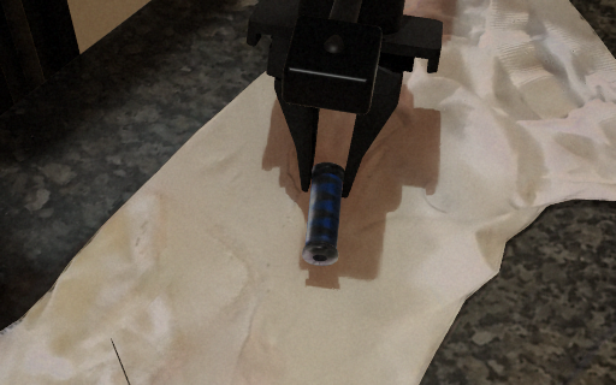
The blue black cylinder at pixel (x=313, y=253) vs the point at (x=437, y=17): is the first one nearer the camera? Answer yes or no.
yes
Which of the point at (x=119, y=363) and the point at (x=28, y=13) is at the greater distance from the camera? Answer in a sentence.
Between the point at (x=119, y=363) and the point at (x=28, y=13), the one lying at greater depth is the point at (x=28, y=13).
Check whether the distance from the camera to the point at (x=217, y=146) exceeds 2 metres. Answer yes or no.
no
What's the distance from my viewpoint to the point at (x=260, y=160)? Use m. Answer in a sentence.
The point at (x=260, y=160) sits 0.694 metres from the camera.
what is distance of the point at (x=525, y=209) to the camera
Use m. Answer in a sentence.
In this image, the depth of the point at (x=525, y=209) is roughly 0.677 metres.
